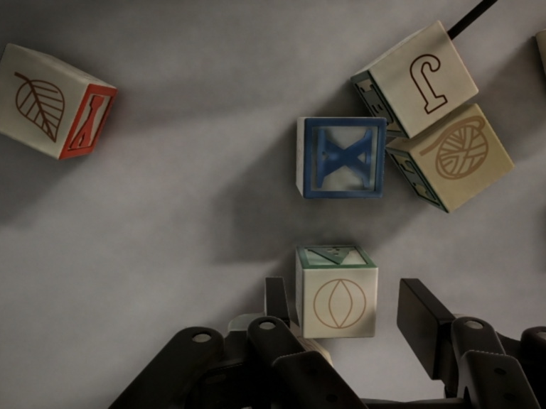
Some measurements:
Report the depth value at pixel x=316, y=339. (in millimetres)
200 millimetres
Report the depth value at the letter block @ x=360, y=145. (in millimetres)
151 millimetres
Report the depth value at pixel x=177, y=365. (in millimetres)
100 millimetres
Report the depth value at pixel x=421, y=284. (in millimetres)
158 millimetres
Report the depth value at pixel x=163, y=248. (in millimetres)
189 millimetres
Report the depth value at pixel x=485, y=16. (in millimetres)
172 millimetres
